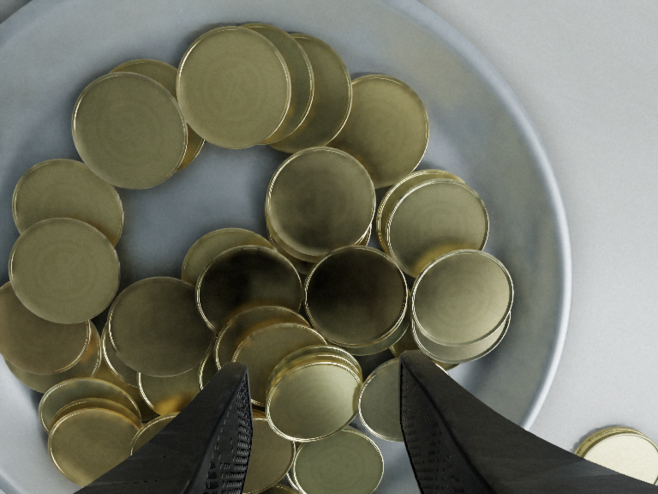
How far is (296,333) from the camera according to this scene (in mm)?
141

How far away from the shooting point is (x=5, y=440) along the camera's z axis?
144mm

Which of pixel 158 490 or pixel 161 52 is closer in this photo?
pixel 158 490

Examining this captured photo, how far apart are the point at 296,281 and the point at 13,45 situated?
9.9 cm

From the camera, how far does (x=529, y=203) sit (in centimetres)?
13.2

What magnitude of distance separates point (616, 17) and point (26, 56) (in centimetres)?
17.0

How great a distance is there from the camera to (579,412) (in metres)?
0.16

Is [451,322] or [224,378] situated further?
[451,322]

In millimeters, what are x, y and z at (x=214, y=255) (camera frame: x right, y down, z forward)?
(-36, 3, 139)

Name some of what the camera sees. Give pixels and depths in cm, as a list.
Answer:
- gold coin (43,262): 13.6 cm

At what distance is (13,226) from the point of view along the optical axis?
5.46 inches

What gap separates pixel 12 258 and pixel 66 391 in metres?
0.05

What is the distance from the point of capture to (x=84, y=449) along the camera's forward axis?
0.15 meters

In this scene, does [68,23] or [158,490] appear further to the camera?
[68,23]

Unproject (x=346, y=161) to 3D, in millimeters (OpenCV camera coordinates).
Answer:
(5, -26, 132)

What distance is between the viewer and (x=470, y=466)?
6.9 cm

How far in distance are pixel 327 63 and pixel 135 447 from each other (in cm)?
13.7

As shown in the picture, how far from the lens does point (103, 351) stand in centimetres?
14.2
